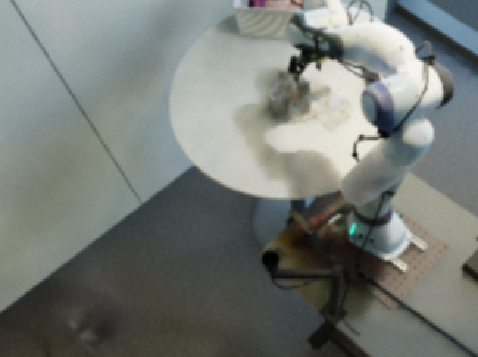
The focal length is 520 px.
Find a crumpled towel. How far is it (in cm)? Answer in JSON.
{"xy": [308, 93], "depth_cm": 184.9}
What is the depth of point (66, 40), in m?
1.980
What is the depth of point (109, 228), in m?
3.009
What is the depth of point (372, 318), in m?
1.716
